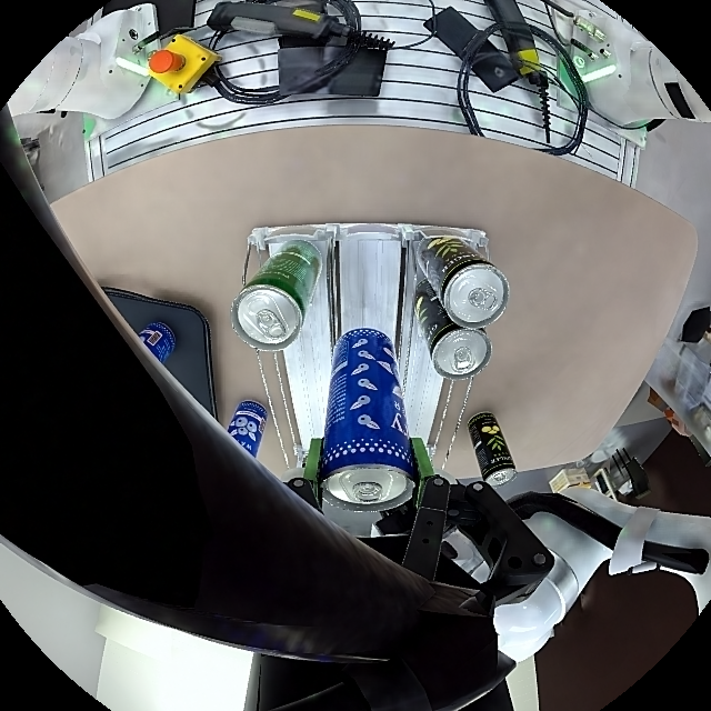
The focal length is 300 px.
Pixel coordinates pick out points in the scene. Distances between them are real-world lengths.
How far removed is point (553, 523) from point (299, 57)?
598 millimetres

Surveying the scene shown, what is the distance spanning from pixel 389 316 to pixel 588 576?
0.343 metres

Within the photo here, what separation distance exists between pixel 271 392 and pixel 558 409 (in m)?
0.500

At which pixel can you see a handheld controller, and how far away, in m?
(309,27), 0.205 m

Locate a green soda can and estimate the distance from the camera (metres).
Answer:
[281,279], 0.194 metres

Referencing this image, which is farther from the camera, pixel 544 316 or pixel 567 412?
pixel 567 412

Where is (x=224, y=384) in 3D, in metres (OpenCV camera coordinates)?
(-0.198, 0.045, 0.421)

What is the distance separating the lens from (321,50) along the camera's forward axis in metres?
0.242

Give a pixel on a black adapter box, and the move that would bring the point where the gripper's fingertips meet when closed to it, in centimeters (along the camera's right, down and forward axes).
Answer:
(366, 79), offset (0.8, -43.2, 10.4)

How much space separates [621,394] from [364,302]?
570mm

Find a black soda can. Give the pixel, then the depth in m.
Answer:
(491,460), 0.374 m

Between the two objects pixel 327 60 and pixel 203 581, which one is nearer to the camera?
pixel 203 581

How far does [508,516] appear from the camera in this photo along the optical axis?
10.1cm

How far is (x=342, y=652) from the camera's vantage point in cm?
1.9

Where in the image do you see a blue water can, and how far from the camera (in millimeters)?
[362, 429], 151 millimeters

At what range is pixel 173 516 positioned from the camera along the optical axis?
0.019 meters

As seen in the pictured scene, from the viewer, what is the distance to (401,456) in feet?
0.471

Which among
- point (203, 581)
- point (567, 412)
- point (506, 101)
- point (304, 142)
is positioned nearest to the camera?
point (203, 581)

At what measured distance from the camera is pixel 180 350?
14.94 inches

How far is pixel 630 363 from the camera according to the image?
0.391 meters

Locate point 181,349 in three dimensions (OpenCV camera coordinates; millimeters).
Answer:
(-251, -9, 378)

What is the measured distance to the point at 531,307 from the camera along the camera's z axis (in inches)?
13.30
